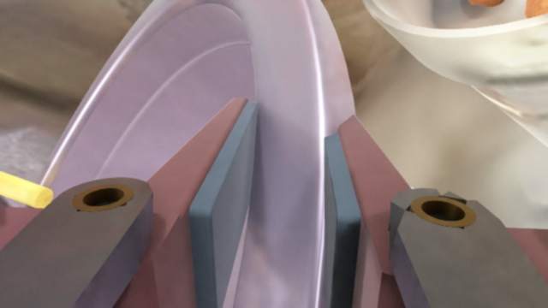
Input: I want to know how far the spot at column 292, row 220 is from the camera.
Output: about 7.2 cm
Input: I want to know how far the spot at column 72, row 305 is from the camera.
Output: about 2.5 cm
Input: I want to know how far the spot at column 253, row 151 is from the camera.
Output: about 9.5 cm
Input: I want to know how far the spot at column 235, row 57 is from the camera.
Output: about 26.2 cm
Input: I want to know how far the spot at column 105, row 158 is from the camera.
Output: about 36.7 cm
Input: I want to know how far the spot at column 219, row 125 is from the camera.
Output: about 8.0 cm
